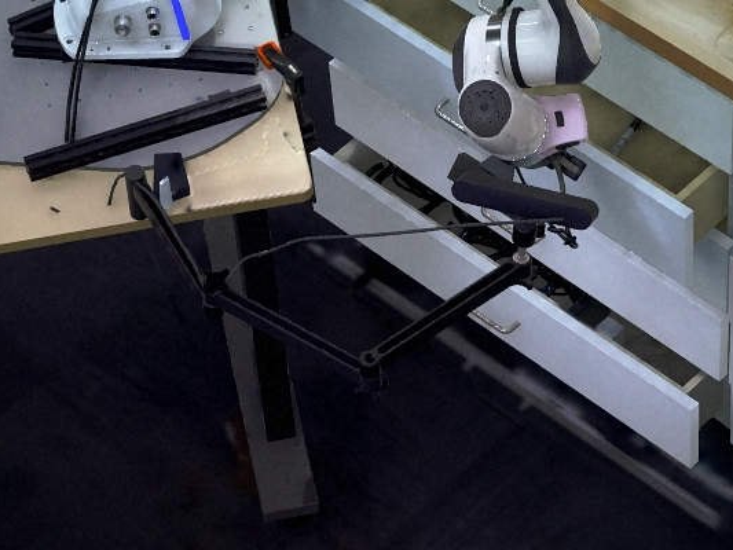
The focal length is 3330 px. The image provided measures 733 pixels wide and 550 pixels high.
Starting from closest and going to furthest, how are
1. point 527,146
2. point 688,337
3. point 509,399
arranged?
point 527,146 < point 688,337 < point 509,399

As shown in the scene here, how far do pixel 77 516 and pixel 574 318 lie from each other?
31.55 inches

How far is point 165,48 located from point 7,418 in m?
0.906

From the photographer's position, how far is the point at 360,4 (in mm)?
4662

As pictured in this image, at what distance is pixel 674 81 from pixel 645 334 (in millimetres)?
630

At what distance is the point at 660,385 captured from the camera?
4.738 m

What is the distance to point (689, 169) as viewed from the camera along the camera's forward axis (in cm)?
457.6

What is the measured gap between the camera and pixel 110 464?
16.502 feet

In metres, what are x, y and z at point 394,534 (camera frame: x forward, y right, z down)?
(4.912, 0.041, 0.382)

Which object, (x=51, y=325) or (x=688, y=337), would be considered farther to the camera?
(x=51, y=325)

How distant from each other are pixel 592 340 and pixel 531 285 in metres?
0.788

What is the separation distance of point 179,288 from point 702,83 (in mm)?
1203

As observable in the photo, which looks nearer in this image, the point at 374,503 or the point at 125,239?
the point at 374,503

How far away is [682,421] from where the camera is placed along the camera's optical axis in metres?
4.741

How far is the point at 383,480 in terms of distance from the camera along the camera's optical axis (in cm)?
497.7

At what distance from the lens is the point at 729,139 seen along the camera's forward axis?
435.5 centimetres

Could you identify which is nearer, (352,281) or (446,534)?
(446,534)

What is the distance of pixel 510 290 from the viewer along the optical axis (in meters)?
4.874

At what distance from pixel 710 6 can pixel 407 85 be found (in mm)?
524

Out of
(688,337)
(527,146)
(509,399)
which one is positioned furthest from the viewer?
(509,399)

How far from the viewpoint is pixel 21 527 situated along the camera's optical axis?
195.43 inches

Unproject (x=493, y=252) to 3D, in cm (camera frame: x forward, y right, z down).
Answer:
(506.6, 19.2, -3.5)

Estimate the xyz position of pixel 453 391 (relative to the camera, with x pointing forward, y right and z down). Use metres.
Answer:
(5.078, 0.132, 0.177)
